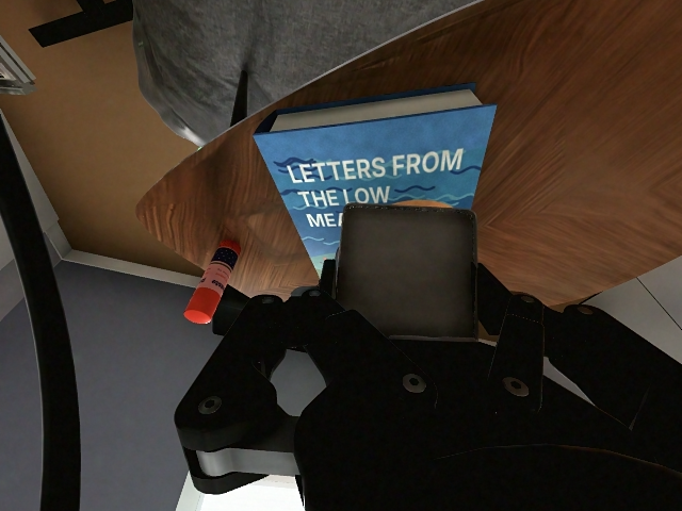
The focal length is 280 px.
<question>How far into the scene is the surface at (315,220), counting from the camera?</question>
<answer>The camera is 0.270 m from the surface at (315,220).</answer>
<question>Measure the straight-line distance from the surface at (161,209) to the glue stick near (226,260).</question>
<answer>That's roughly 0.094 m.</answer>
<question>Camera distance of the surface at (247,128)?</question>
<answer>Somewhere near 0.252 m.</answer>
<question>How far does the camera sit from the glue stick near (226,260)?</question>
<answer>The depth is 0.336 m.</answer>
